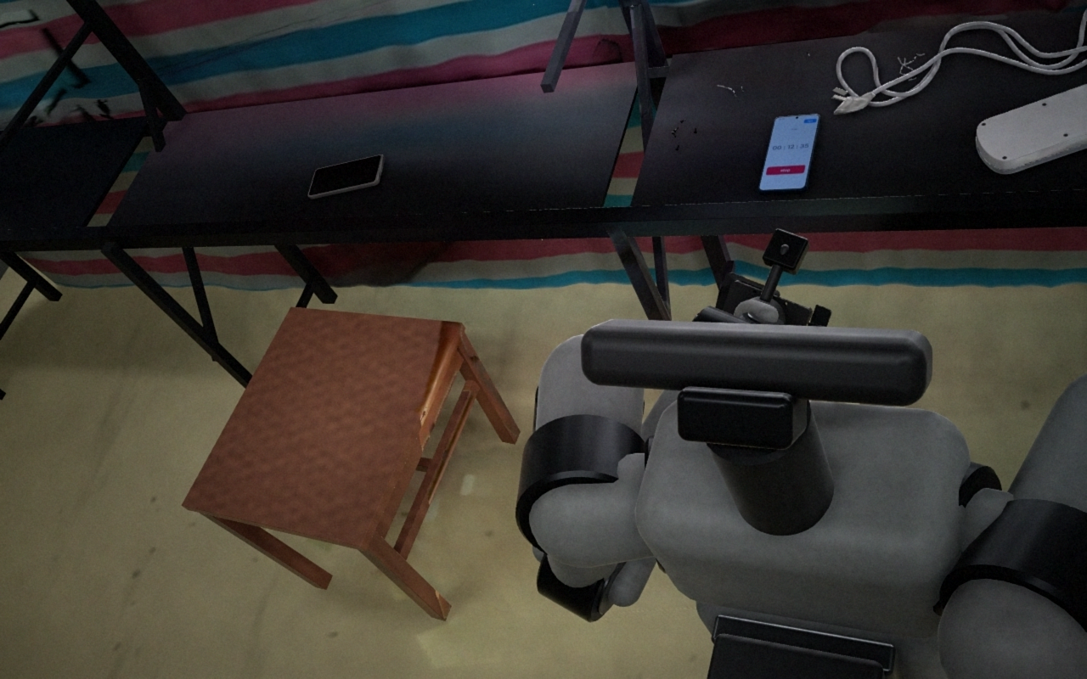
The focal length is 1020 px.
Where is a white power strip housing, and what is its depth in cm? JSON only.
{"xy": [1045, 129], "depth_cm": 143.0}
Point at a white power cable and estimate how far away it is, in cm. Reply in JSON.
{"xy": [848, 102], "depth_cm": 160.0}
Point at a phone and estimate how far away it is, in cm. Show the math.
Pixel: (788, 131)
Edges: (766, 149), (813, 159)
Apparent size = √((813 − 766)² + (159 − 149)²) = 48 px
Physical size ≈ 7.9 cm
Depth = focal length × physical size ÷ apparent size = 1020 × 7.9 ÷ 48 = 167.9 cm
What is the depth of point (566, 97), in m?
1.90
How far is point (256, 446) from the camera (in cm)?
206.8
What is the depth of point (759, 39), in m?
1.79
